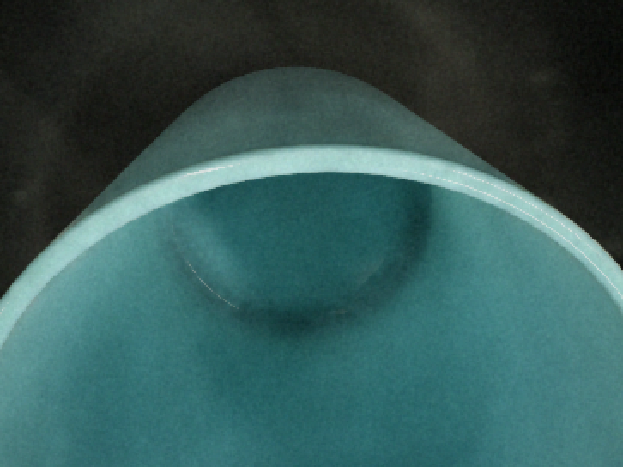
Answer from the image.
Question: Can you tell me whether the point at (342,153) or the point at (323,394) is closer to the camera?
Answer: The point at (342,153).

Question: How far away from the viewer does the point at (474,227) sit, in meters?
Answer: 0.138 meters.

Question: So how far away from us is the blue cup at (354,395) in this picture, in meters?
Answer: 0.153 meters.

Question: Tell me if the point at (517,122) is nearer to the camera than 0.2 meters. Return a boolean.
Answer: True

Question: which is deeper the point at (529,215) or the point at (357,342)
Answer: The point at (357,342).

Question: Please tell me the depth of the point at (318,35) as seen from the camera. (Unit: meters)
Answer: 0.154 meters.

